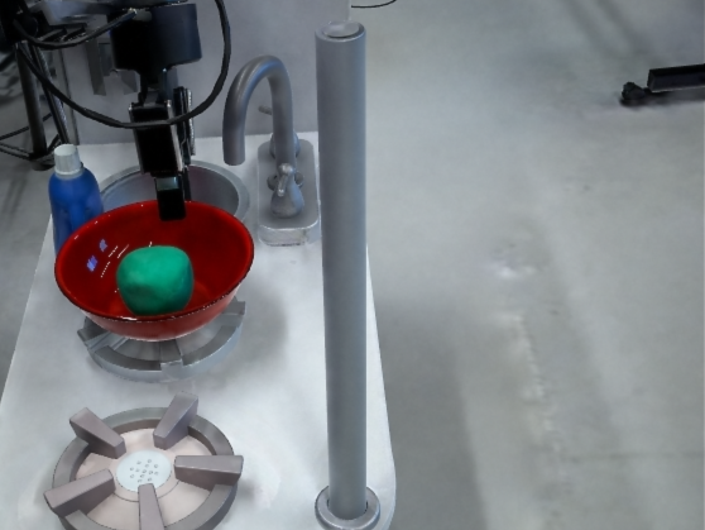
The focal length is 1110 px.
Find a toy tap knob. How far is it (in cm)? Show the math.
Location: (286, 201)
Edges: (287, 163), (287, 218)
Size in the image = 218 - 163 = 55 px
Physical size ~ 5.2 cm
Depth = focal length * physical size / size in the image = 1110 * 5.2 / 55 = 104.9 cm
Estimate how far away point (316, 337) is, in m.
0.902
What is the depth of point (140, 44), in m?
0.874
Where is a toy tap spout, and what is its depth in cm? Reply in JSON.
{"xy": [239, 87], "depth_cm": 92.5}
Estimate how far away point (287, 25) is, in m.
1.088
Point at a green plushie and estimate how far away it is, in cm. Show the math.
Location: (166, 291)
Edges: (117, 286), (193, 274)
Size in the image = sqrt((193 - 117)**2 + (286 - 274)**2) = 77 px
Physical size ~ 6.0 cm
Depth = focal length * physical size / size in the image = 1110 * 6.0 / 77 = 86.5 cm
